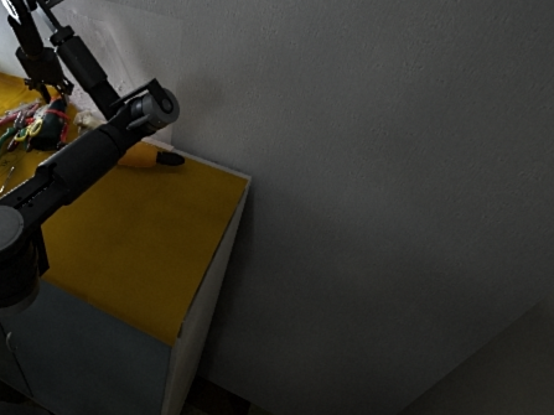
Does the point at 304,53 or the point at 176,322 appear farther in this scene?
the point at 304,53

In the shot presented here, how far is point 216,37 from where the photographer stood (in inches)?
36.20

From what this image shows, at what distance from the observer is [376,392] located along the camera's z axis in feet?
5.934

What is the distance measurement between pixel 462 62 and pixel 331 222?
21.71 inches

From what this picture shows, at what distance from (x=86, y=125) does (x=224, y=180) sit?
45.7 cm

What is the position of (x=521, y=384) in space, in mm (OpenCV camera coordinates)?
(560, 415, 1260)

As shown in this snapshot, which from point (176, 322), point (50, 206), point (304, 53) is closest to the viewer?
point (50, 206)

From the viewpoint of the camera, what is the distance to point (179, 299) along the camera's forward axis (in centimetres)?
83.1

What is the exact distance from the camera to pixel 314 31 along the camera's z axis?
0.879m

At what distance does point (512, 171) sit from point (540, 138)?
9.5cm

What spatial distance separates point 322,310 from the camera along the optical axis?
1551 mm

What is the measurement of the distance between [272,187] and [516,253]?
24.27 inches

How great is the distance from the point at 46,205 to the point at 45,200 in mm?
11

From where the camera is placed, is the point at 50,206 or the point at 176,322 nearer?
the point at 50,206

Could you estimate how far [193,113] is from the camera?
1.085 metres

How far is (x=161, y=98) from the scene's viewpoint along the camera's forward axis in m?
0.689

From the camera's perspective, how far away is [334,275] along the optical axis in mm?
1413

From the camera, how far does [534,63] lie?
870mm

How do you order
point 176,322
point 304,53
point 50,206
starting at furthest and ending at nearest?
point 304,53 → point 176,322 → point 50,206

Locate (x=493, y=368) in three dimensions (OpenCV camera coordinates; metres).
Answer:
(0.553, 0.421, 1.382)

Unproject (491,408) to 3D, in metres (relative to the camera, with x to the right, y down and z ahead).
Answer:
(0.522, 0.510, 1.341)

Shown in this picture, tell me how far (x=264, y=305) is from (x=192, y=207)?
0.733 metres
